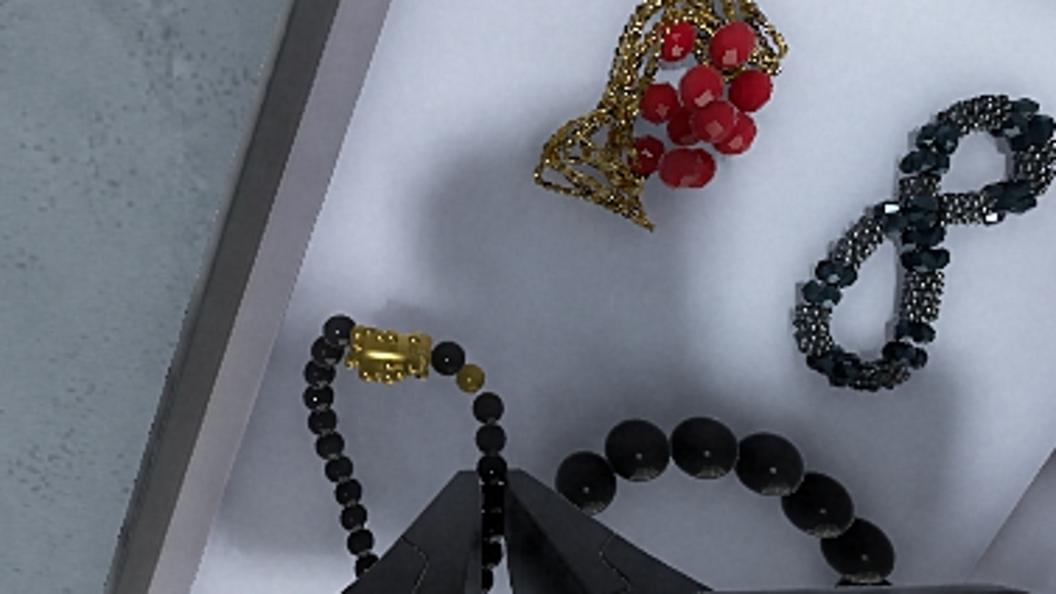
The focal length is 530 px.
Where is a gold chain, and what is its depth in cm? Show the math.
Location: (707, 113)
Endpoints: (613, 61), (747, 151)
Size in the image = √((747 - 613)² + (151 - 61)²) = 161 px
Real size ≈ 3.5 cm
Depth = focal length × real size / size in the image = 530 × 3.5 / 161 = 11.5 cm
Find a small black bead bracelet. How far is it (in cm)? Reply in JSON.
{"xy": [376, 360], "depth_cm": 9.4}
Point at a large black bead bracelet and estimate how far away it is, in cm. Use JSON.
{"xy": [844, 542], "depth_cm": 12.7}
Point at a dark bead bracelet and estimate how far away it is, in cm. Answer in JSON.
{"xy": [917, 197], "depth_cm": 11.4}
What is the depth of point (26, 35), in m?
0.14
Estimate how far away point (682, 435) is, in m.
0.13
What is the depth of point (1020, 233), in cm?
12.3
